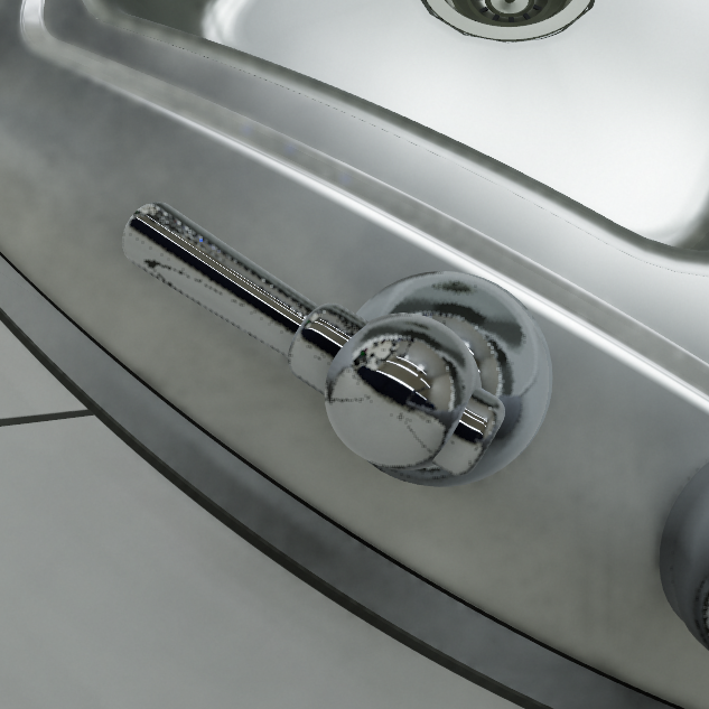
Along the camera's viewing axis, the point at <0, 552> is 10.1 cm out.
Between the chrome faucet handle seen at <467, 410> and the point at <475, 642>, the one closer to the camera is the chrome faucet handle seen at <467, 410>.
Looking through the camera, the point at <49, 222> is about 19.2 cm away.
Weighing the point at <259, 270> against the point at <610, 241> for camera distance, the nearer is the point at <259, 270>.
